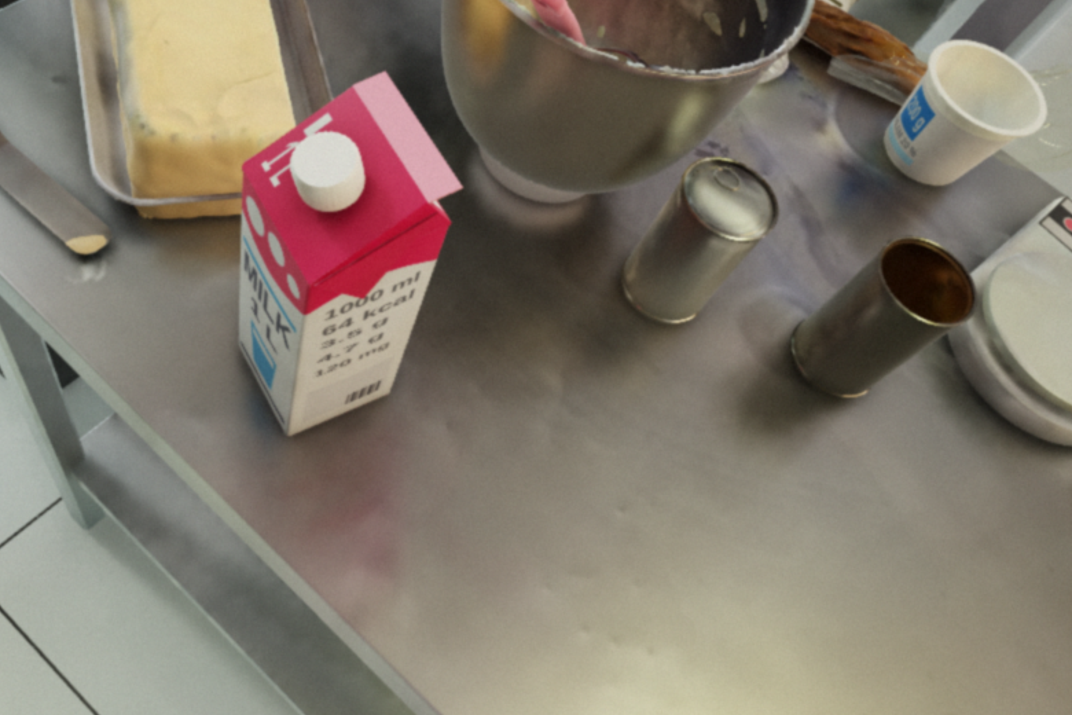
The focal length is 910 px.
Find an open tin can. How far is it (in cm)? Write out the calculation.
Pixel: (840, 344)
Edges: (847, 281), (915, 355)
Apparent size = √((915 − 847)² + (355 − 281)²) = 100 px
Actual size ≈ 6.3 cm
Depth = focal length × actual size / apparent size = 910 × 6.3 / 100 = 57.3 cm
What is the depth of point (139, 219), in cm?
60.1
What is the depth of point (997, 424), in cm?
66.1
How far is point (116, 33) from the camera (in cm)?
58.6
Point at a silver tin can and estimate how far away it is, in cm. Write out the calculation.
Pixel: (716, 231)
Edges: (633, 307), (755, 170)
Apparent size = √((755 − 633)² + (307 − 170)²) = 183 px
Actual size ≈ 12.1 cm
Depth = focal length × actual size / apparent size = 910 × 12.1 / 183 = 60.2 cm
